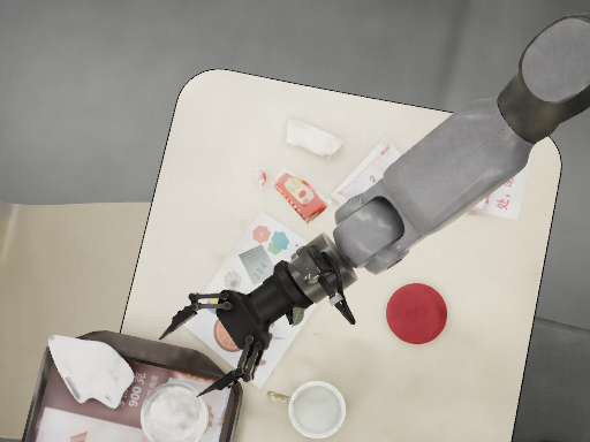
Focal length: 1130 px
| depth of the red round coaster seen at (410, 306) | 1.6 m |
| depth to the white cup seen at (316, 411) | 1.6 m |
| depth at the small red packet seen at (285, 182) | 1.7 m |
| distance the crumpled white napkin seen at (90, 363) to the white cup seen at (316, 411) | 0.3 m |
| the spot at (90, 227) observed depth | 2.0 m |
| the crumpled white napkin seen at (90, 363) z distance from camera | 1.6 m |
